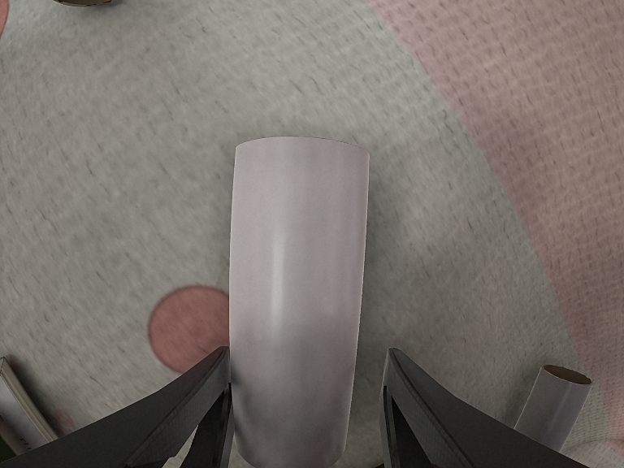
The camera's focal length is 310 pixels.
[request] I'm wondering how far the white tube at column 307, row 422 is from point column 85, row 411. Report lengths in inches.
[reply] 4.1 inches
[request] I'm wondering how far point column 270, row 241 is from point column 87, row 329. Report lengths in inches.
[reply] 3.4 inches
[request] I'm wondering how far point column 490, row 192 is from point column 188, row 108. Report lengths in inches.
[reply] 5.6 inches
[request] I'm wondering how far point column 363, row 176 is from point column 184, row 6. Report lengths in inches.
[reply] 3.9 inches
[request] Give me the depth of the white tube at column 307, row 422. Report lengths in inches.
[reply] 2.9 inches
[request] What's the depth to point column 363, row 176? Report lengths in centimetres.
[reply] 7.9 centimetres
